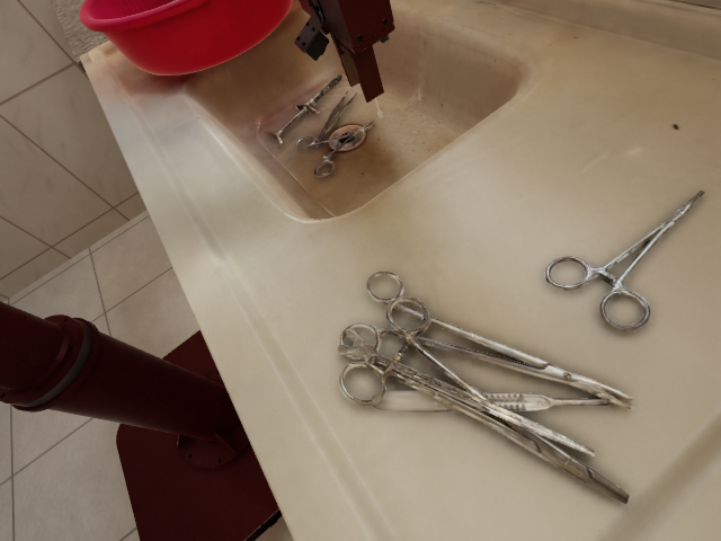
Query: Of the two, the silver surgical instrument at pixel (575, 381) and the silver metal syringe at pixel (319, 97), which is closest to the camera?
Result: silver surgical instrument
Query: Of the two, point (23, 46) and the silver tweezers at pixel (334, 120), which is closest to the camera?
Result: silver tweezers at pixel (334, 120)
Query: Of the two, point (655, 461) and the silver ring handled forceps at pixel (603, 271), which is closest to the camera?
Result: point (655, 461)
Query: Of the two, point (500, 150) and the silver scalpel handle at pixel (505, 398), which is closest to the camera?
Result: silver scalpel handle at pixel (505, 398)
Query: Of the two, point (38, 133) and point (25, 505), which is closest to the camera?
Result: point (25, 505)
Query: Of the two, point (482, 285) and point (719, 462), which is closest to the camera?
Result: point (719, 462)
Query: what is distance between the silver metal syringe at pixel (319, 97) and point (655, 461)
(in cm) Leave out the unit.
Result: 60.4
